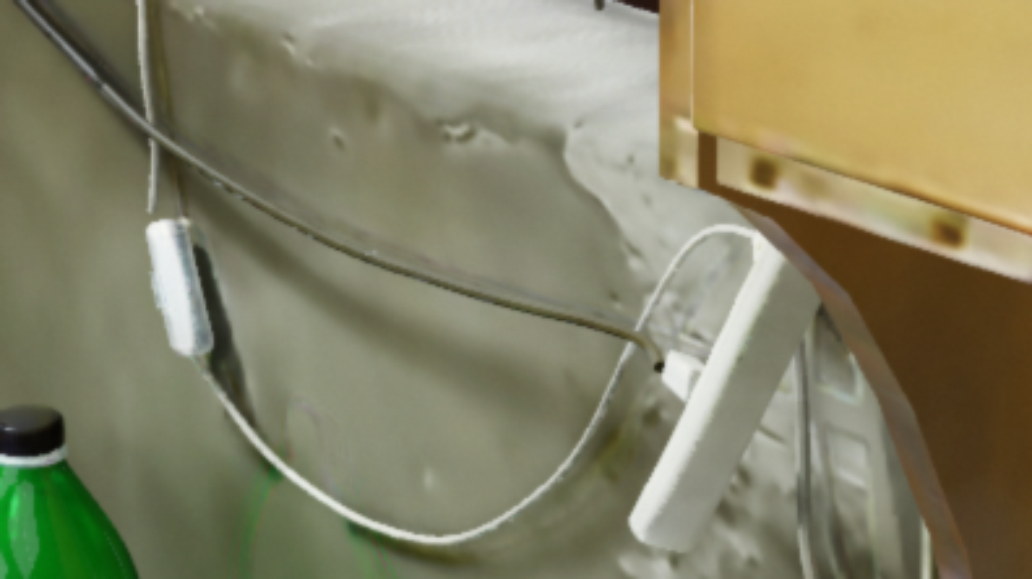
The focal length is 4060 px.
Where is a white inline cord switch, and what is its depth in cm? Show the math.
Pixel: (175, 238)
Endpoints: (161, 222), (192, 354)
Size in pixels = √((192 - 161)² + (354 - 222)²) = 136 px
Physical size ≈ 5.8 cm
Distance from the camera = focal length × physical size / size in pixels = 4060 × 5.8 / 136 = 173.1 cm
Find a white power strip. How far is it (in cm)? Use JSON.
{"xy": [736, 392], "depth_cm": 146.3}
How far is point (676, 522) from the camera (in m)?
1.48
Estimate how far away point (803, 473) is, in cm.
153.1
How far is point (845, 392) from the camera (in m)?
1.52
